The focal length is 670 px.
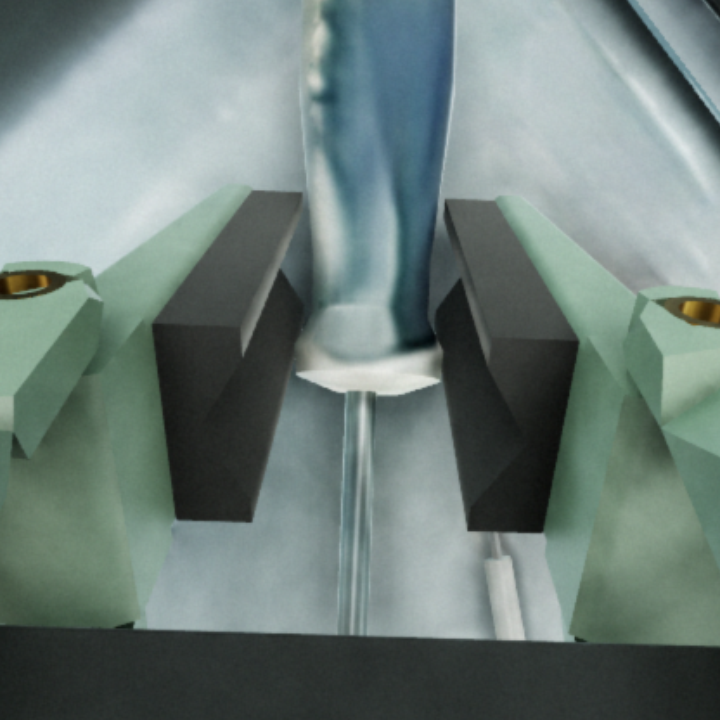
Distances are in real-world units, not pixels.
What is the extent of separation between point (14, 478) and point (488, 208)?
7.0 centimetres

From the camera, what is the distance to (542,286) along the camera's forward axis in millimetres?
68

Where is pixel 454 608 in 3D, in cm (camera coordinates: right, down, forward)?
(1.6, 4.2, 11.3)

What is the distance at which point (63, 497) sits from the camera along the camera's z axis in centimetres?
5.1

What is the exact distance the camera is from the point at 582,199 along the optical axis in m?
0.122

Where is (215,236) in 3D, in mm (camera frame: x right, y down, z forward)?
(-17, -15, 80)

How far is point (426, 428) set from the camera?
4.60 inches

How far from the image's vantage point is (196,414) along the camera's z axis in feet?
0.202

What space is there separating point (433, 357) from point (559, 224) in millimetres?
47

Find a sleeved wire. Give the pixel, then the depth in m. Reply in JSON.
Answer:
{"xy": [507, 629], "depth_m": 0.108}

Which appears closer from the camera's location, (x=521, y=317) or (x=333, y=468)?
(x=521, y=317)

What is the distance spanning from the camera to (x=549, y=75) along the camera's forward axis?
0.413 feet

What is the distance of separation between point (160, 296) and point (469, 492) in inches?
1.38

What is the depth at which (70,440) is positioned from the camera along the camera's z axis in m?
0.048

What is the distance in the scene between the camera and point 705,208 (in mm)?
122

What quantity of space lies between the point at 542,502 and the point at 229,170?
87 mm

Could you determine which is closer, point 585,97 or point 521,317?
point 521,317
